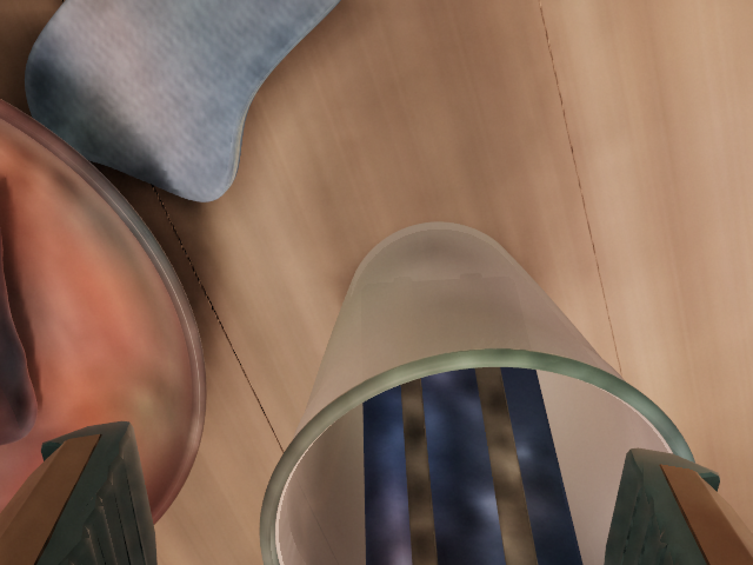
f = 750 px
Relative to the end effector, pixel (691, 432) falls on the right.
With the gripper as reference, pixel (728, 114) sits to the right.
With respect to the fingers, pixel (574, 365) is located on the right.
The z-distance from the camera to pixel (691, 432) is 321 mm.
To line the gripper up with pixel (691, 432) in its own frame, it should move 135 mm to the right and 118 mm down.
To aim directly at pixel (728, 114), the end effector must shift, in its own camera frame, up.
